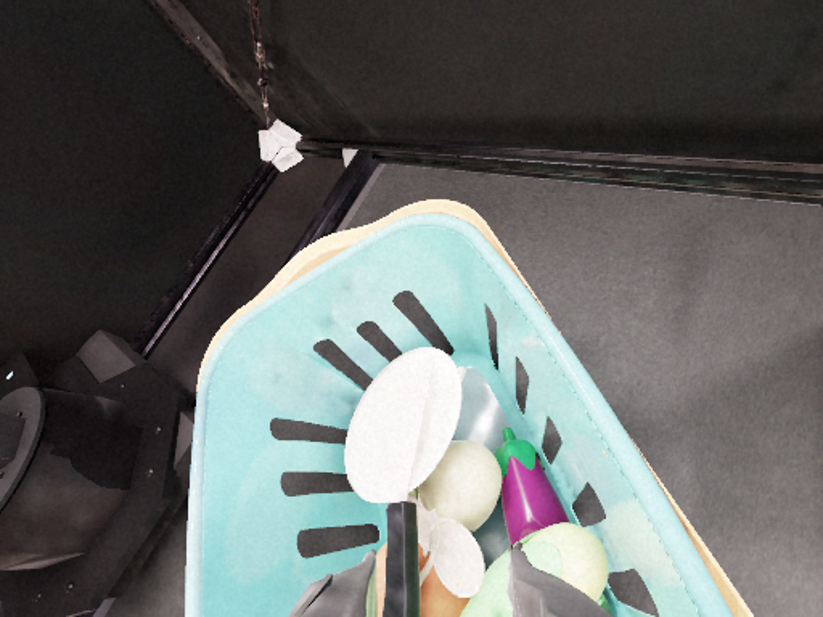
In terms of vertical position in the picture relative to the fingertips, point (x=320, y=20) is further up.
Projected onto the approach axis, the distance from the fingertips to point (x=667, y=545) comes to 2.5 cm.
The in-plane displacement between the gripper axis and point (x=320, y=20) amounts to 8.5 cm left and 26.7 cm up.
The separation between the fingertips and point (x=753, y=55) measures 29.4 cm.
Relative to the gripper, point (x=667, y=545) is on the right.
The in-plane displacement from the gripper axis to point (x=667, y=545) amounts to 6.4 cm right and 1.7 cm down.
